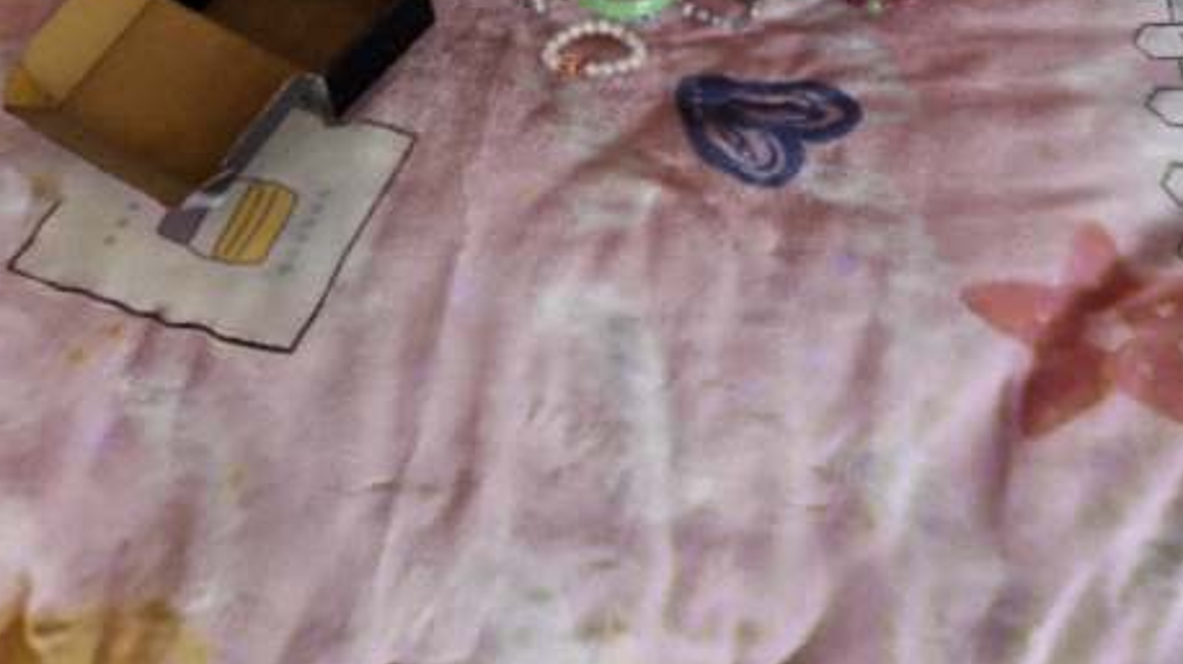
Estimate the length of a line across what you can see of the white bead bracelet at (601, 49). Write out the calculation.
Physical span: about 7.0 cm
Endpoints: (542, 49), (645, 49)
Span in pixels = 645 - 542 = 103 px
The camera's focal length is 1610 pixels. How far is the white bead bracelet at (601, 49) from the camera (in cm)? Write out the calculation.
Depth = focal length * physical span / span in pixels = 1610 * 7.0 / 103 = 109.4 cm
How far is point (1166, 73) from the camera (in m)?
1.111
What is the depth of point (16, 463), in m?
0.855
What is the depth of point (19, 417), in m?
0.875
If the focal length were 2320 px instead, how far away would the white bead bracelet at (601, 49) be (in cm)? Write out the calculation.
Depth = focal length * physical span / span in pixels = 2320 * 7.0 / 103 = 157.7 cm
